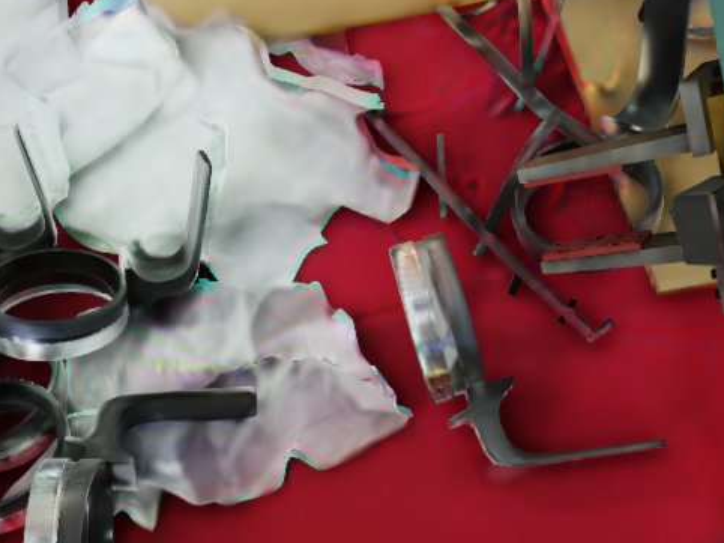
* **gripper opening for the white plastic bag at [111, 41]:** 3.2 inches
